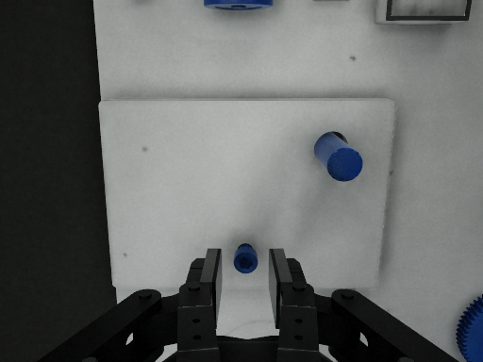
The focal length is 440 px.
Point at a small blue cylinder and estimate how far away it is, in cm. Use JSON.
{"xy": [244, 264], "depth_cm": 23.7}
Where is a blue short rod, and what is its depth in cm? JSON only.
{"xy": [338, 165], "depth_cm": 19.5}
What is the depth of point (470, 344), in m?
0.27
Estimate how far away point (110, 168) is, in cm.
23.3
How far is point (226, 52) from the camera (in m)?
0.23
